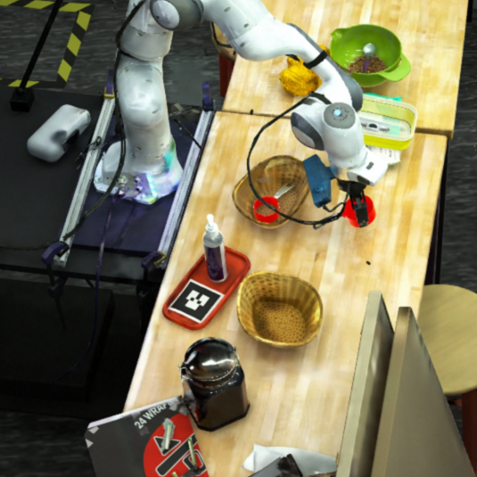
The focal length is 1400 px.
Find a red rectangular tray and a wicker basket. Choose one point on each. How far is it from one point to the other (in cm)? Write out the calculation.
Red rectangular tray: pixel (193, 302), depth ≈ 322.4 cm
Wicker basket: pixel (292, 316), depth ≈ 319.5 cm
Gap across the image ≈ 23.0 cm
Depth gap = 322.4 - 319.5 = 2.9 cm
Straight-line distance = √(gap across the image² + depth gap²) = √(23.0² + 2.9²) = 23.2 cm
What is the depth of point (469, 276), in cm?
449.4
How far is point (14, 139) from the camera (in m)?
3.71
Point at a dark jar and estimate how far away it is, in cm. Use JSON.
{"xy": [210, 374], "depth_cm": 289.2}
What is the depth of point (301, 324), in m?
3.18
